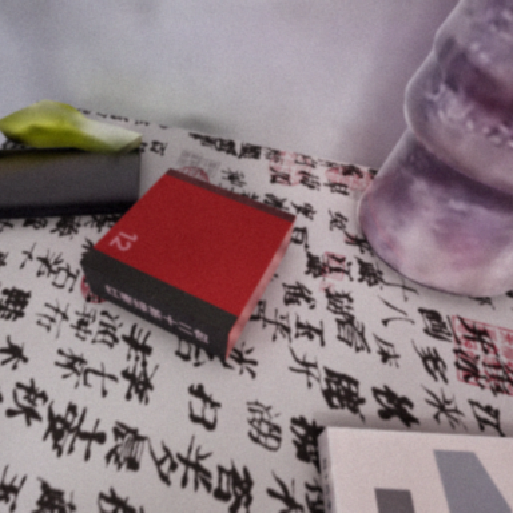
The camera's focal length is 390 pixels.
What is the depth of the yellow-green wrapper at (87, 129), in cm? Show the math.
Actual size ~ 12.7 cm
Opposite edges: (2, 117), (141, 137)
Apparent size = sqrt((141 - 2)**2 + (137 - 117)**2) = 140 px
Depth = focal length * actual size / apparent size = 390 * 12.7 / 140 = 35.4 cm
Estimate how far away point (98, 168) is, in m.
0.320
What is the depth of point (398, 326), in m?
0.250
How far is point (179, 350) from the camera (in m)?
0.234
